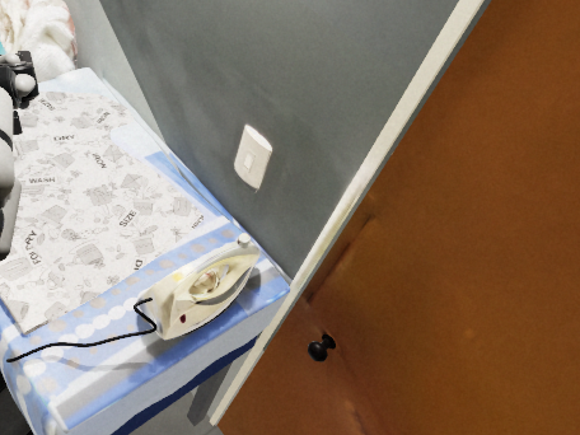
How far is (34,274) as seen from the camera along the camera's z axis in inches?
30.24

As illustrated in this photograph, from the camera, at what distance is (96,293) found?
0.783 m

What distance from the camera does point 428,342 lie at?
2.512ft

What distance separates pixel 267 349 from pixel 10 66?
841 millimetres

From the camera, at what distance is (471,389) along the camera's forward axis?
74.4 cm

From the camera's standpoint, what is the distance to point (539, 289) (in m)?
0.603

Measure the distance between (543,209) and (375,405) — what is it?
0.551m

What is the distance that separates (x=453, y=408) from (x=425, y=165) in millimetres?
432

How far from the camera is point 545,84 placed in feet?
1.670

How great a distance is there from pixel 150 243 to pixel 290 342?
1.346 ft

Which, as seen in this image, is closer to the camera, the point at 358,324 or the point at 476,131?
the point at 476,131

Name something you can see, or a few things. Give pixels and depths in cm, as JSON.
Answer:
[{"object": "white wall light switch", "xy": [257, 168], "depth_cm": 87.4}, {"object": "cream steam iron", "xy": [199, 303], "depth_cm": 76.3}]

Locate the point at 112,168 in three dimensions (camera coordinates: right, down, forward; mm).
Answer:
(-405, -112, 980)

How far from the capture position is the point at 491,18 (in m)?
0.517

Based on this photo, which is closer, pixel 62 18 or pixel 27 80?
pixel 27 80

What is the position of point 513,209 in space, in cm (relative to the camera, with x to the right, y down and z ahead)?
(27.5, -1.0, 58.5)

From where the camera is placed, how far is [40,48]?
1.142 meters

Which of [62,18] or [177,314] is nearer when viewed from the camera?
[177,314]
